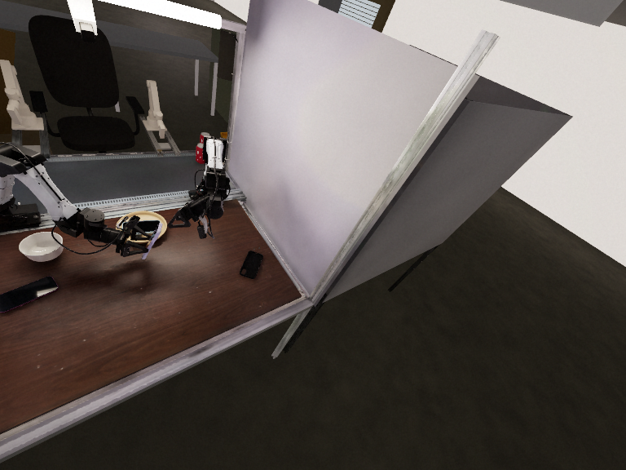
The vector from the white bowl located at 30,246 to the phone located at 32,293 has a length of 20 centimetres.
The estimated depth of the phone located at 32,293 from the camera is 75 centimetres.
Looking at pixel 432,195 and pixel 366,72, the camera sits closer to pixel 366,72.
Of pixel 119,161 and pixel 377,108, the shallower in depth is pixel 377,108.
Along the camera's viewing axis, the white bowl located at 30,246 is 83 centimetres out.
